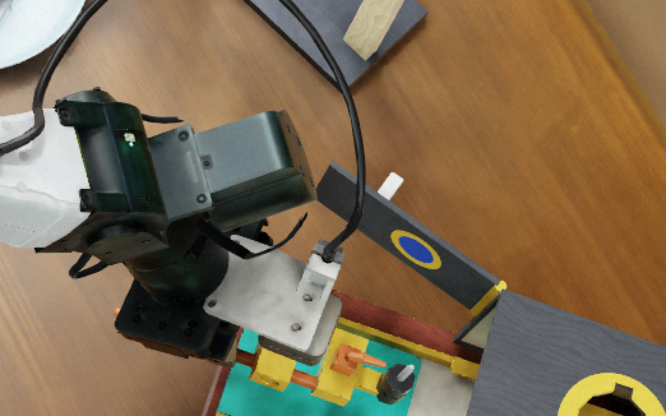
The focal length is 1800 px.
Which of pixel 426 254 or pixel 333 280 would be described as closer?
pixel 333 280

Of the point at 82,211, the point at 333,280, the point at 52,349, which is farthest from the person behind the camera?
the point at 52,349

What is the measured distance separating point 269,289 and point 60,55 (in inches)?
8.34

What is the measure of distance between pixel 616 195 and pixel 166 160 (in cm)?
51.2

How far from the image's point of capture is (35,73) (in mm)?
1352

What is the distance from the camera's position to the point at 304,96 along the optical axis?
139.2 cm

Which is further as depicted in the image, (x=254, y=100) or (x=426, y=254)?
(x=254, y=100)

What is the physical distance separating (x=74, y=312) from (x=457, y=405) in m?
0.28

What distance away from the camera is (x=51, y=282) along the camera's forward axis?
130.1 cm

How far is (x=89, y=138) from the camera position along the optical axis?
37.97 inches

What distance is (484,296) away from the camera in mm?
1215

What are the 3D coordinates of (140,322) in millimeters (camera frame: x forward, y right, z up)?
(1119, -119, -71)

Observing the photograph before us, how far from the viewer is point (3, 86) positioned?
1343mm

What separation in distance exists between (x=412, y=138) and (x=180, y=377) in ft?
0.87

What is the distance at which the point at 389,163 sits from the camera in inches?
54.63

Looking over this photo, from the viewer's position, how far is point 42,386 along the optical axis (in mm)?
1275

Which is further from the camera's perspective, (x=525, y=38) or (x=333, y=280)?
(x=525, y=38)

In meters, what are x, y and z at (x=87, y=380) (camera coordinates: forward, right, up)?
(1.283, -0.175, -0.123)

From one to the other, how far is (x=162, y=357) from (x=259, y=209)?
296mm

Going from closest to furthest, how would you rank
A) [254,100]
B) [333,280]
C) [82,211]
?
1. [82,211]
2. [333,280]
3. [254,100]

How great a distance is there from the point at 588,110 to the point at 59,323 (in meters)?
0.46

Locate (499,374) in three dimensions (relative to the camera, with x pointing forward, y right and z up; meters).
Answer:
(1.168, 0.108, -0.108)

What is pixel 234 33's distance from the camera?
1.40m
